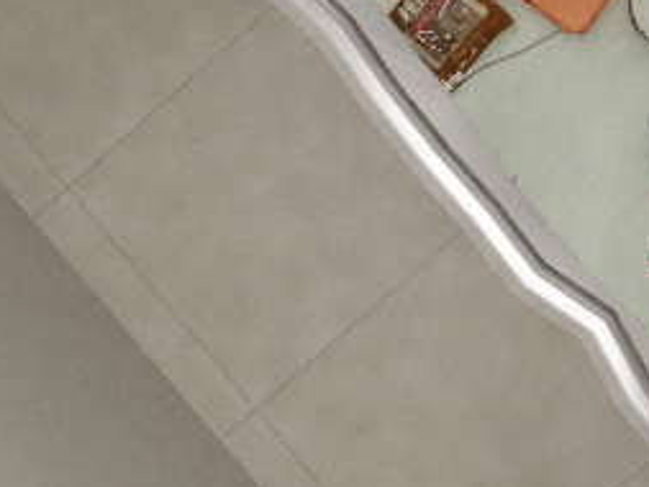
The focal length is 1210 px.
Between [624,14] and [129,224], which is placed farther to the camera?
[129,224]

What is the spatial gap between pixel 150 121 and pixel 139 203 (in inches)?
6.70

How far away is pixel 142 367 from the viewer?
2.490 metres

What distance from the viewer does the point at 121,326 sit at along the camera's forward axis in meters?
2.563

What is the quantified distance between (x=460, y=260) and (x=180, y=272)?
57.6 cm

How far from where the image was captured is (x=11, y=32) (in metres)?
2.591

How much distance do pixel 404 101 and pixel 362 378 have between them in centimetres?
202.9

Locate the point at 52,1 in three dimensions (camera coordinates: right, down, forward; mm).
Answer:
(-555, -501, 2573)

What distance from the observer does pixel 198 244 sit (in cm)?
253.7

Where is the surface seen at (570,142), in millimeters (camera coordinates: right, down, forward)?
(345, -142, 1670)

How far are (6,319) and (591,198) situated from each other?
104.9 centimetres

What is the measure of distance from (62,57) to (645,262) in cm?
140.5

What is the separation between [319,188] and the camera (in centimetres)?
248.8

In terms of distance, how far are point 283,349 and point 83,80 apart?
0.692 metres

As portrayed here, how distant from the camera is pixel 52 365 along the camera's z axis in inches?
85.32

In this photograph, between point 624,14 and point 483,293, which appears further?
point 483,293

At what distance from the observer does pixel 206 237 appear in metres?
2.534

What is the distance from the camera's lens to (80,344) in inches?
91.66

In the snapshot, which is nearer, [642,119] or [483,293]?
[642,119]

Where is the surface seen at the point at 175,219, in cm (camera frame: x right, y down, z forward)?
(-30.1, -5.1, 254.4)

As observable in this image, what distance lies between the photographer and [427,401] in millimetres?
2465
